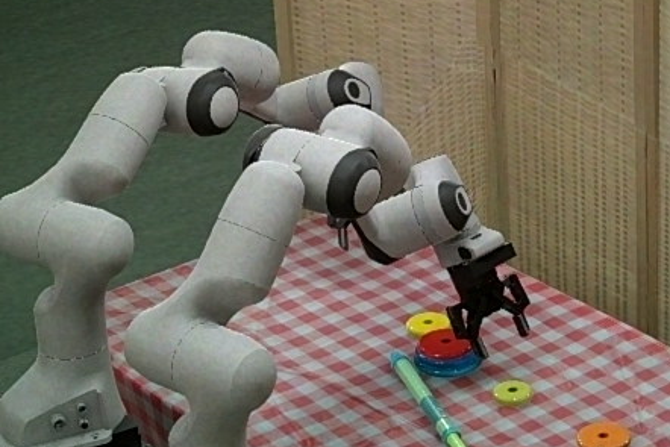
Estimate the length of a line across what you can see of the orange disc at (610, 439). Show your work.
Actual size ~ 8.9 cm
Endpoints: (576, 439), (632, 439)
Size in pixels = 632 - 576 = 56 px
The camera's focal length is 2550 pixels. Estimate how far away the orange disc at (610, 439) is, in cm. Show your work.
Depth = focal length * actual size / size in pixels = 2550 * 8.9 / 56 = 405.3 cm
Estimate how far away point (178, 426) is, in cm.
366.8
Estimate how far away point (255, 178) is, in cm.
365.2
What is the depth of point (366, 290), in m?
4.585
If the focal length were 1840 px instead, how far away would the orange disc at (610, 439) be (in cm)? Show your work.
Depth = focal length * actual size / size in pixels = 1840 * 8.9 / 56 = 292.4 cm
